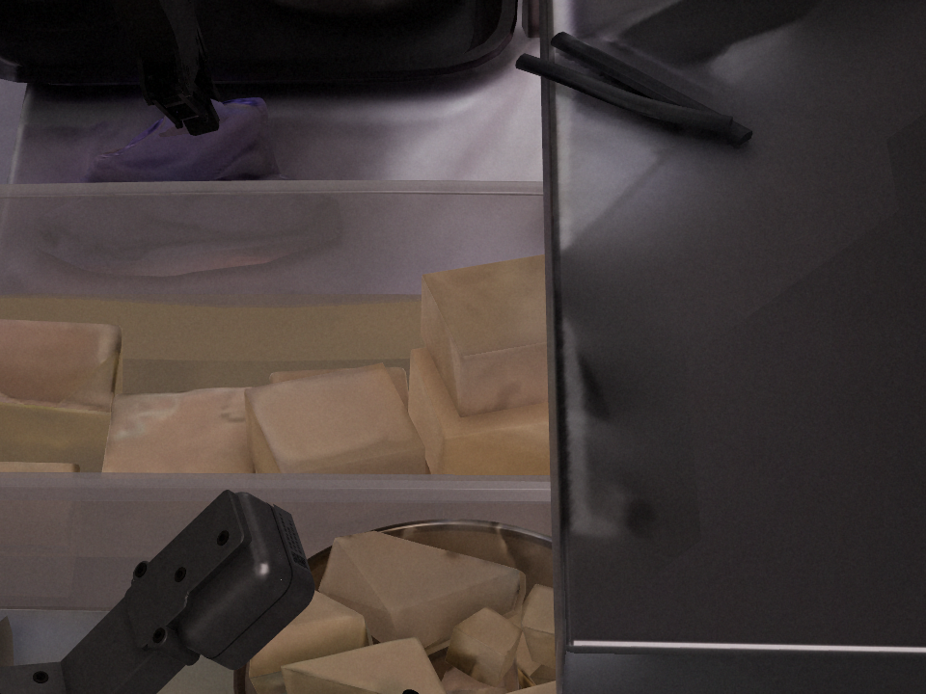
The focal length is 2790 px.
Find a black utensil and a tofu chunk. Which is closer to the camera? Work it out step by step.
Black utensil: pixel (672, 109), depth ≈ 92.8 cm
Tofu chunk: pixel (488, 636), depth ≈ 117.0 cm
Comparison: 92.8 < 117.0
Closer to the camera: black utensil
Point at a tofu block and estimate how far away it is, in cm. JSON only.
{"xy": [46, 364], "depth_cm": 148.4}
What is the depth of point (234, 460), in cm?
142.4
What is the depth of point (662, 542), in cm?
77.8
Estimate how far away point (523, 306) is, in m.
1.391
